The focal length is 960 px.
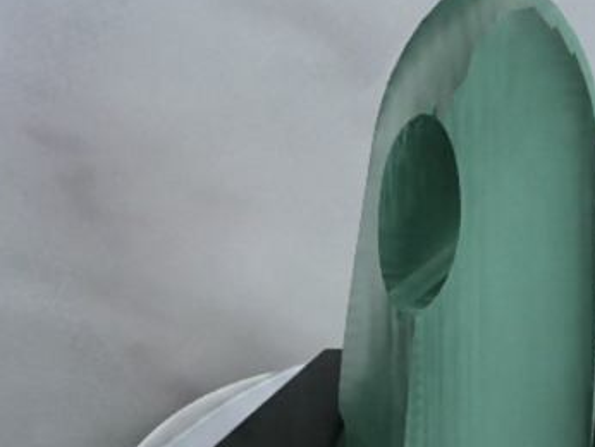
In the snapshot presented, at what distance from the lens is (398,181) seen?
0.231 feet

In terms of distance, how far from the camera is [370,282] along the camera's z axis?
0.074 meters

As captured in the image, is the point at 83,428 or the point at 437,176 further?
the point at 83,428

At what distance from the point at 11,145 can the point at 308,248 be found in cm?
13.0

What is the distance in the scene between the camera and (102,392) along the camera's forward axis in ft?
1.278

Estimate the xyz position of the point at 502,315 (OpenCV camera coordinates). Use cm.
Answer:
(1.5, 0.7, 6.8)

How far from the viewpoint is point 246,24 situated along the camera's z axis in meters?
0.395

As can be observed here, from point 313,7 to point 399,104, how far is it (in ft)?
1.150

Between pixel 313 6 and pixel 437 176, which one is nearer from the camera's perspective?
pixel 437 176

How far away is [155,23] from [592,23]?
0.218 metres

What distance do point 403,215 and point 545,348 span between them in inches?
0.57

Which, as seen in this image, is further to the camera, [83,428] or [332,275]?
[332,275]

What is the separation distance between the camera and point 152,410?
1.308ft

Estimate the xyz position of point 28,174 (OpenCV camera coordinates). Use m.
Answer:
(-0.102, -0.019, 0.368)

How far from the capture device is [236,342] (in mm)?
410

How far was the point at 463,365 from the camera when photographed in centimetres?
7.1

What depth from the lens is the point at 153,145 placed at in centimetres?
38.6

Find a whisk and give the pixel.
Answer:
(477, 415)
